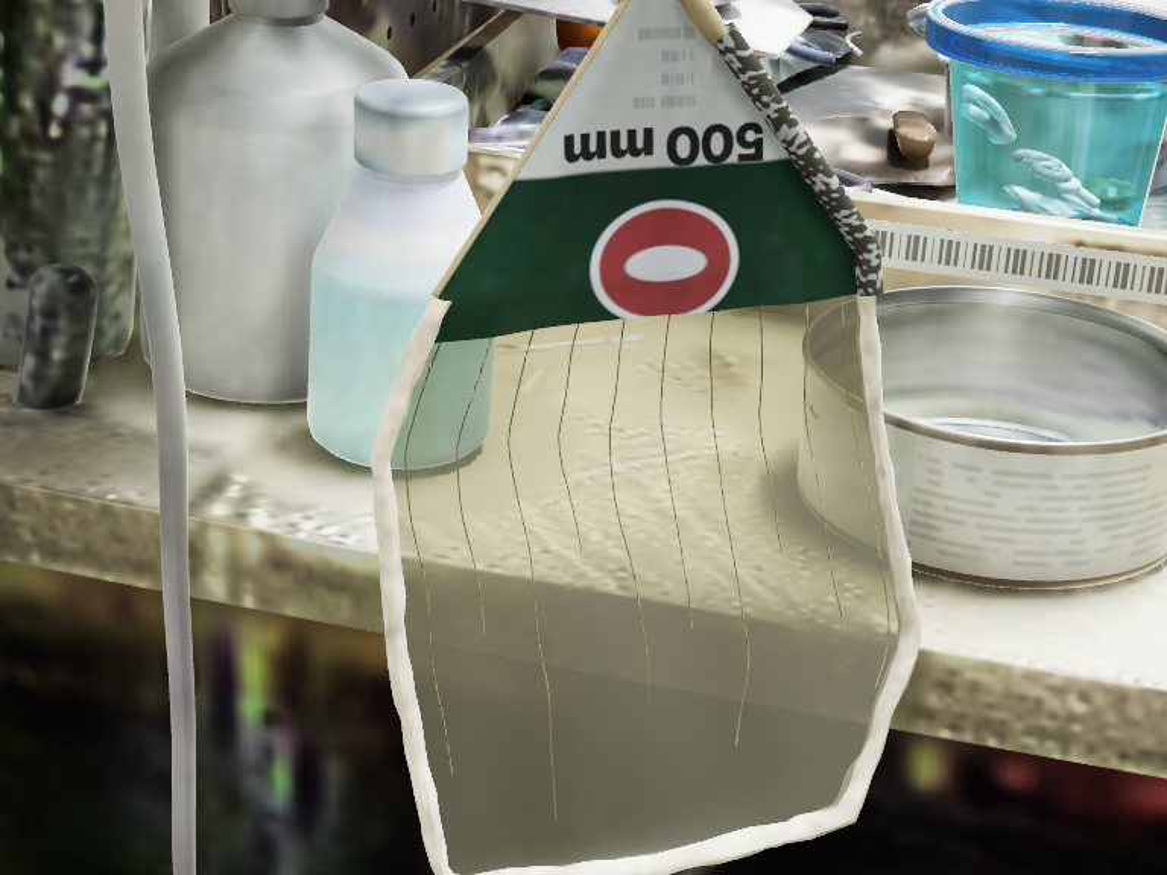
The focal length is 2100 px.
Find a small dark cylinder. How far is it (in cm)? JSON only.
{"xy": [55, 368], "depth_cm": 47.1}
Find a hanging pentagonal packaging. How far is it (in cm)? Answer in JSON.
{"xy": [634, 681], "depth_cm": 37.7}
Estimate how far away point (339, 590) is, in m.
0.431
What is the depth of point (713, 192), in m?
0.375
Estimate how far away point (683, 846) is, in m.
0.376
